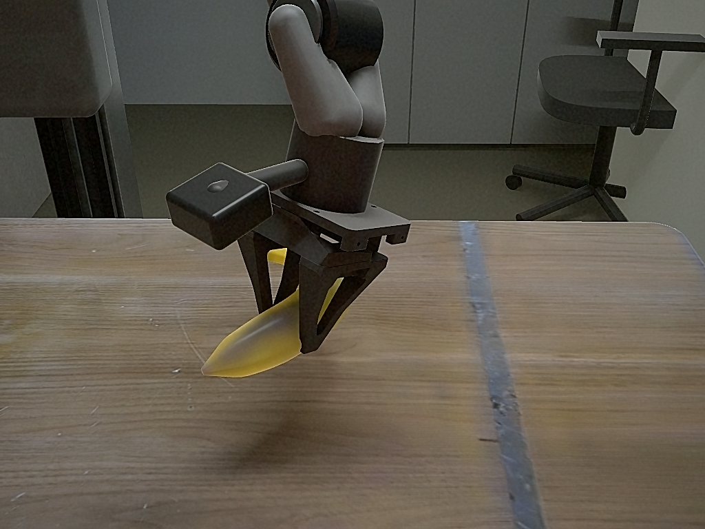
The point at 193,388 has a depth from the camera of 570 millimeters.
The photo places the point at 15,501 at a depth of 480 millimeters.
Of the point at 280,358 and the point at 489,371, the one farther from the camera is the point at 489,371.
The point at 1,230 appears at a camera distance of 766 millimeters.
Taking depth into account, the point at 15,501 and the point at 417,488 are 256 millimeters apart.
The vector from the point at 193,388 to the point at 164,488 has a length of 95 millimeters.
The direct distance between the point at 1,230 and the point at 489,371 works out to 510 millimeters.
